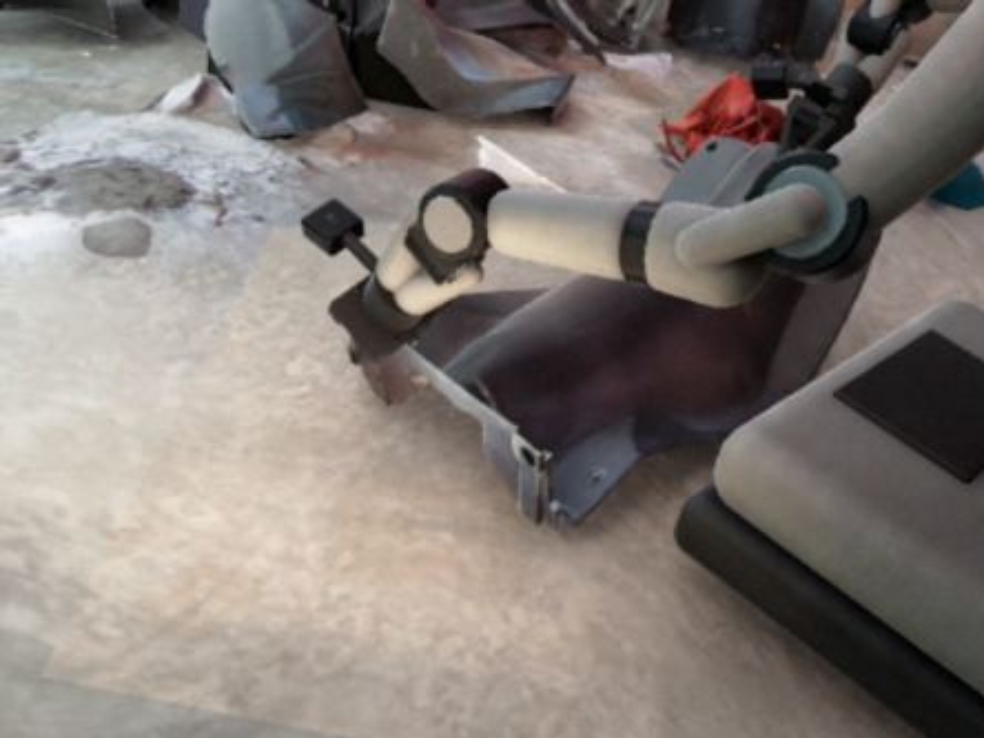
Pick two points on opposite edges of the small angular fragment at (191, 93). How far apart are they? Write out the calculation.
Physical size ≈ 8.3 cm
Edges: (168, 92), (232, 95)
Size in the image = √((232 − 168)² + (95 − 92)²) = 64 px
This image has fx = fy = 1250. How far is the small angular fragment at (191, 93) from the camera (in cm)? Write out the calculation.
Depth = focal length × physical size ÷ size in the image = 1250 × 8.3 ÷ 64 = 162.1 cm
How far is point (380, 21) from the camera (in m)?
1.778
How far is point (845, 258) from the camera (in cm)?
85.6
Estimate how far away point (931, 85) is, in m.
0.825
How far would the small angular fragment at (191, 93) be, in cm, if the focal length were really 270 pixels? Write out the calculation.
Depth = focal length × physical size ÷ size in the image = 270 × 8.3 ÷ 64 = 35.0 cm
